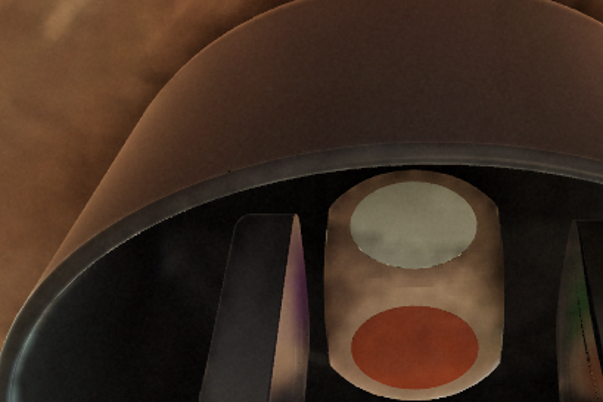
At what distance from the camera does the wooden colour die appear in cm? 10.4
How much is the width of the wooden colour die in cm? 2.1
